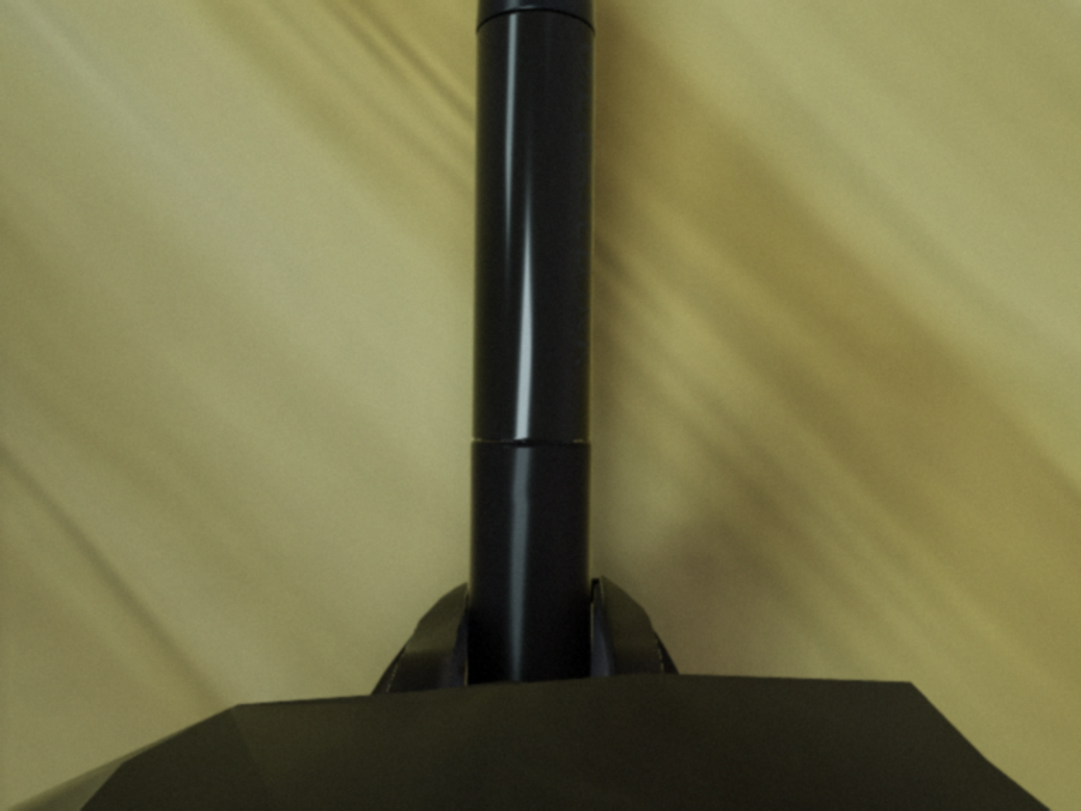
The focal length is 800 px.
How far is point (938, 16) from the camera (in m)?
0.168
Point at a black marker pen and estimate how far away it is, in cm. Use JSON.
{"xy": [532, 113], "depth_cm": 11.2}
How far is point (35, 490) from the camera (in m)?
0.157
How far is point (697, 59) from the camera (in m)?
0.167
